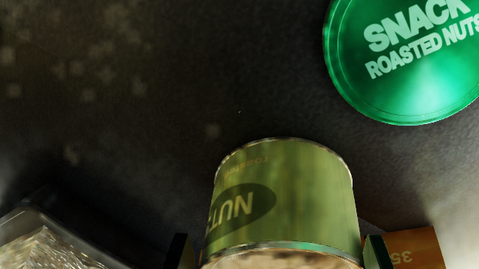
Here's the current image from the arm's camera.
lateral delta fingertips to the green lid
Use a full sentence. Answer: The arm's lateral step to align the jaws with the green lid is 6.2 centimetres to the right.
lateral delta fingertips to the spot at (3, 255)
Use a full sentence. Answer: The arm's lateral step to align the jaws with the spot at (3, 255) is 26.2 centimetres to the left.
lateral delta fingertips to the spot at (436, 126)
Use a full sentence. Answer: The arm's lateral step to align the jaws with the spot at (436, 126) is 8.6 centimetres to the right.
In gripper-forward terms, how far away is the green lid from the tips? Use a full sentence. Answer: The approach-axis offset between the TCP and the green lid is 0.5 centimetres.
